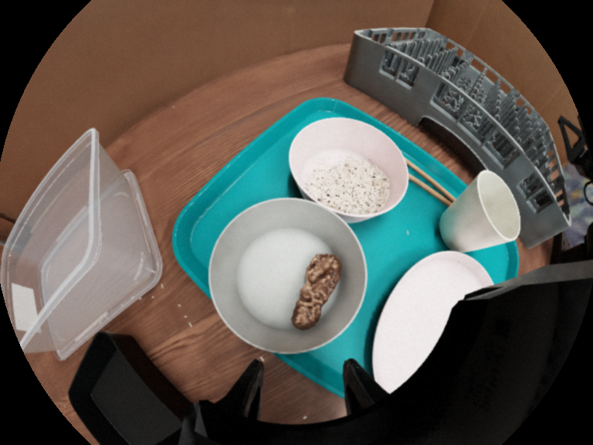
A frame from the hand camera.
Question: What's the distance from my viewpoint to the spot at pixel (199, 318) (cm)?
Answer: 18.0

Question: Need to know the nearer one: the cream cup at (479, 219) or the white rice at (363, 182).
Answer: cream cup

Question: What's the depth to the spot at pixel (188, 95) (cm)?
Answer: 31.1

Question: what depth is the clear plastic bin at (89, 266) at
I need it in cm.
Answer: 9.3

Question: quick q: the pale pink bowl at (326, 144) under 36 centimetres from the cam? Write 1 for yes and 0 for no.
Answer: 1

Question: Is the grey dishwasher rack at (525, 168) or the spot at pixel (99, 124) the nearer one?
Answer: grey dishwasher rack at (525, 168)

